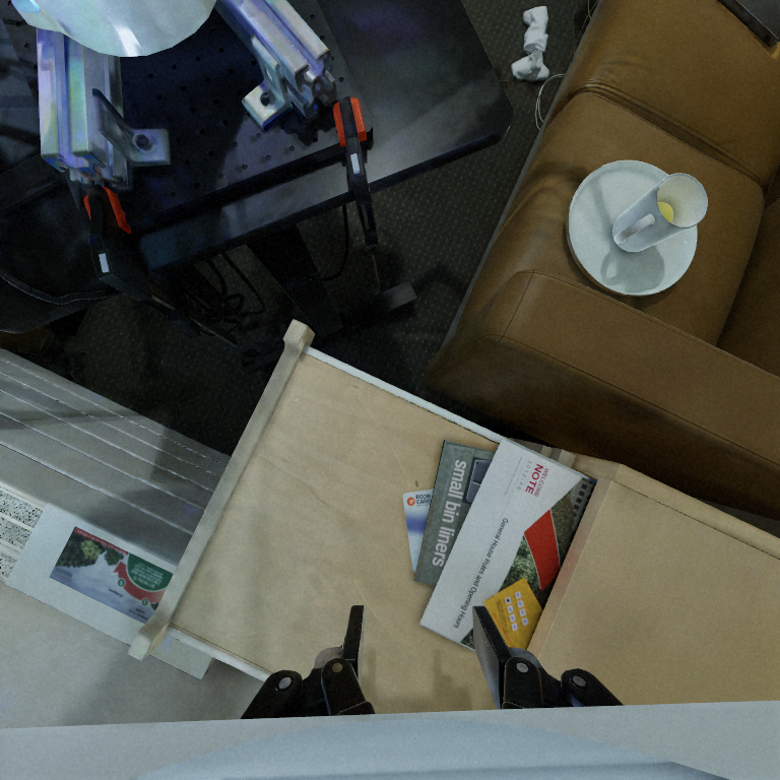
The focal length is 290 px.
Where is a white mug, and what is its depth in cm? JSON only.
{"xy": [639, 233], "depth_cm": 51.5}
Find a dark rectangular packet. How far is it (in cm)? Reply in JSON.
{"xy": [456, 474], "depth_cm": 32.6}
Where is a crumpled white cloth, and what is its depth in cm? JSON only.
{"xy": [535, 43], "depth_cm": 110.2}
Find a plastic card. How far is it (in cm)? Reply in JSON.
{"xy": [417, 512], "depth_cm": 32.6}
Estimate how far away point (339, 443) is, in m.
0.33
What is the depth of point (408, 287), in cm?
98.4
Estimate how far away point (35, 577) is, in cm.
40.0
